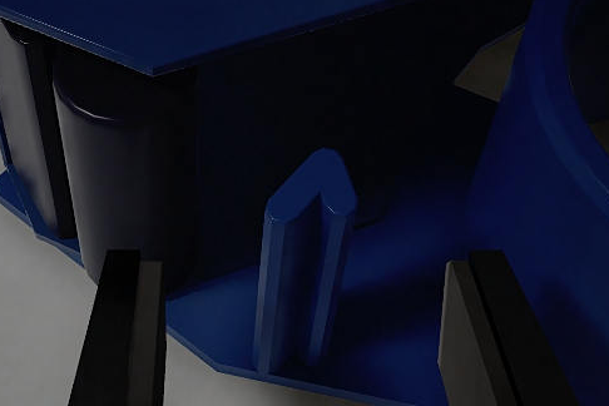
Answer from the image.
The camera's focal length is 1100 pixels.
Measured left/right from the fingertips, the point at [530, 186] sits 31 mm right.
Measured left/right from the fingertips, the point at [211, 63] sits 12 mm left.
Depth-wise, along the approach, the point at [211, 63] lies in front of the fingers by 71 mm.
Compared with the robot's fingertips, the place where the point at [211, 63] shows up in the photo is higher.
